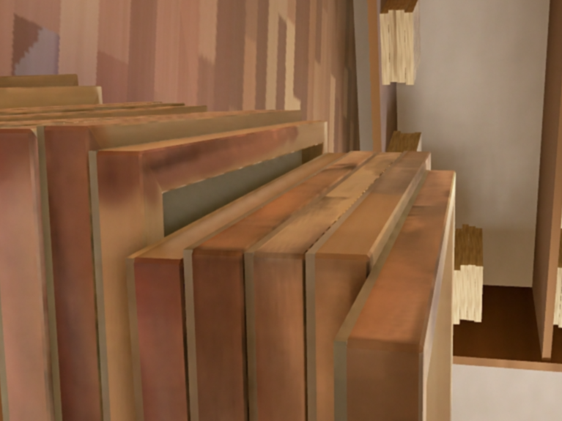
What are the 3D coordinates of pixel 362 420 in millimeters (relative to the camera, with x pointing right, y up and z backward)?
(12, -32, -108)

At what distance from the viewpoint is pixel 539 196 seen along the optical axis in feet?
6.138

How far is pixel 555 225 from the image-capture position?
1.584 m

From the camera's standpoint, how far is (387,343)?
0.106m

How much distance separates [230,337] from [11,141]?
0.071m

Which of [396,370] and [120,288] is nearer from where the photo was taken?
[396,370]

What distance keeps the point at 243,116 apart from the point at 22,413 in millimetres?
142

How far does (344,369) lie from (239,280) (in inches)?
1.93

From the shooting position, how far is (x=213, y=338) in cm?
15.6

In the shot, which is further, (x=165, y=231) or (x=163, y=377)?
(x=165, y=231)

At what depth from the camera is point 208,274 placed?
15.4 centimetres

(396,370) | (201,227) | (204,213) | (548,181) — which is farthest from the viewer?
(548,181)

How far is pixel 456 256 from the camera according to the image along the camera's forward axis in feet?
5.856

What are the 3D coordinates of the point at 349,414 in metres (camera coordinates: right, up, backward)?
(0.011, -0.031, -0.109)

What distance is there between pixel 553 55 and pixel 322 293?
163.1 centimetres

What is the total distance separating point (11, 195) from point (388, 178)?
137 millimetres

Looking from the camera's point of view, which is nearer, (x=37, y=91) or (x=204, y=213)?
(x=204, y=213)

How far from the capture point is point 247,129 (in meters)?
0.270

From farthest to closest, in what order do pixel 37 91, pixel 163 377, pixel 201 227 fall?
pixel 37 91
pixel 201 227
pixel 163 377

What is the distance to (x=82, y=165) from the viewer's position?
16.8cm

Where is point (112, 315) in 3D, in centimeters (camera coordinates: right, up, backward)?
(-4.1, -2.6, -17.3)

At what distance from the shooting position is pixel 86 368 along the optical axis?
177 mm

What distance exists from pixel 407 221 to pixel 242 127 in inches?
3.97
